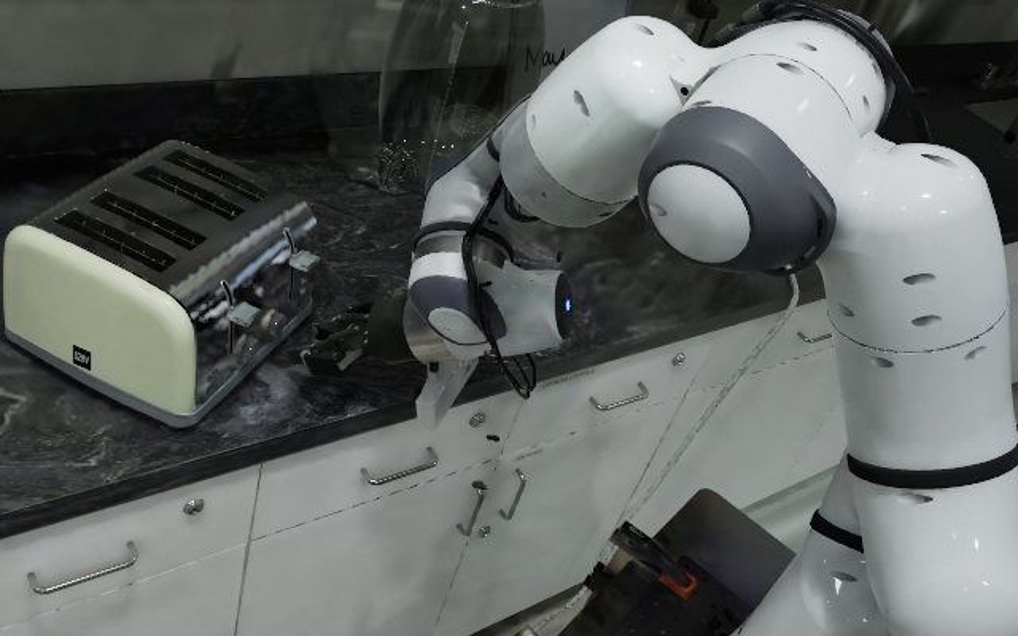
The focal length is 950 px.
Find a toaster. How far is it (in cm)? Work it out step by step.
Location: (102, 307)
Edges: (42, 211), (283, 338)
Span in the image = sqrt((283 - 42)^2 + (338 - 211)^2) = 272 px
Actual span: about 28.9 cm
Depth = focal length * actual span / span in the image = 950 * 28.9 / 272 = 100.9 cm
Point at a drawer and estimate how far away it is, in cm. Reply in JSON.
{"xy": [77, 562], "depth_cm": 102.6}
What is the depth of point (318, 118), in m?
1.564
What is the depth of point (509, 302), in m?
0.912
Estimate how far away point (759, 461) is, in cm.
208.9
